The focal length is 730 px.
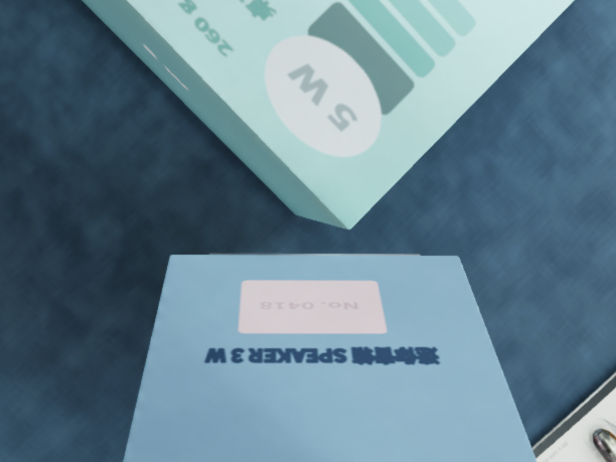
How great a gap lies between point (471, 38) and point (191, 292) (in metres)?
0.13

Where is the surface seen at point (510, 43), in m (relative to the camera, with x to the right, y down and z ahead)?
(0.066, -0.061, 0.238)

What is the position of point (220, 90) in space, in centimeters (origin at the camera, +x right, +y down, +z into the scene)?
(-2.6, -4.3, 22.2)

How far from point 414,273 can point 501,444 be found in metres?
0.05

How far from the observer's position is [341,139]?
0.23 meters

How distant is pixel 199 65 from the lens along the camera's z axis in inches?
8.70

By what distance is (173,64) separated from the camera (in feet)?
0.80

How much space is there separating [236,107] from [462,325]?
10.4 cm

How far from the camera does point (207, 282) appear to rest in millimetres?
169

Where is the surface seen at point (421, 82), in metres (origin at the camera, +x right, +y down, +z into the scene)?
(0.036, -0.047, 0.233)

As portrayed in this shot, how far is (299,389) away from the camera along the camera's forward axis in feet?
0.45

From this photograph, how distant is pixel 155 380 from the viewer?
0.14 meters

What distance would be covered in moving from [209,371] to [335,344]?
26 millimetres

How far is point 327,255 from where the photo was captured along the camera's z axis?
7.05 inches

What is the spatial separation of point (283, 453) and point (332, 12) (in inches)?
5.84

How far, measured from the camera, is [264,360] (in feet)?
0.48

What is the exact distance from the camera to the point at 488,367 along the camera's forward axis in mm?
144
